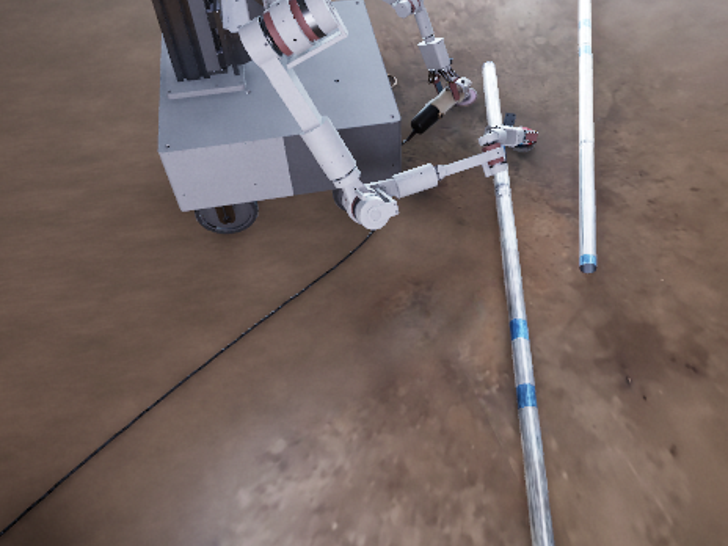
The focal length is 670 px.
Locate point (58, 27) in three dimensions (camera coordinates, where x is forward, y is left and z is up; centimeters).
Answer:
(257.7, 114.1, 92.2)

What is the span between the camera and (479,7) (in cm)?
257.1

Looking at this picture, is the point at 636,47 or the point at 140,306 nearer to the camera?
the point at 140,306

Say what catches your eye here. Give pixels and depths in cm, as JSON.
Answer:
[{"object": "angle grinder", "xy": [444, 101], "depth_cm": 210.3}]

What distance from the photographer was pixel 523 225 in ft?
6.139

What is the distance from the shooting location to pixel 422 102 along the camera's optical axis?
2.224 meters

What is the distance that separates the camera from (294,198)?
1.976 metres

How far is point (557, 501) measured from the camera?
1.394 meters

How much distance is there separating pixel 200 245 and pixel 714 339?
4.511 ft

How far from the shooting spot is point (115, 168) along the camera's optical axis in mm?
2086

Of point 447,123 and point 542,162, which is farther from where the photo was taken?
point 447,123

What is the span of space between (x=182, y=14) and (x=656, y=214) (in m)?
1.366

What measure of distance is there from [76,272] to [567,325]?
130.2cm

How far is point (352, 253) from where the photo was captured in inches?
72.03

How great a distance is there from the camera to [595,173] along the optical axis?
1985 mm

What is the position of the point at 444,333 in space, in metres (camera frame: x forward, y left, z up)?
(1.664, -0.204, -0.152)

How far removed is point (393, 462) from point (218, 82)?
100.2 cm
